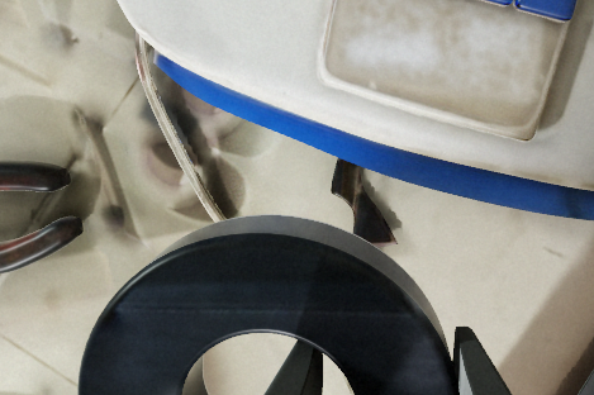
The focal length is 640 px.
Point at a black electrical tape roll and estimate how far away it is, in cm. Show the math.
Position in the image: (300, 294)
Edge pixels: (96, 321), (439, 321)
Size in pixels = 439 - 96 = 343 px
True size: about 6.6 cm
Depth = focal length * true size / size in pixels = 640 * 6.6 / 343 = 12.3 cm
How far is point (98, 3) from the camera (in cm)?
27.4
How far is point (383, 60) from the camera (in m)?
0.217
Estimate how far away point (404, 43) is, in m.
0.216
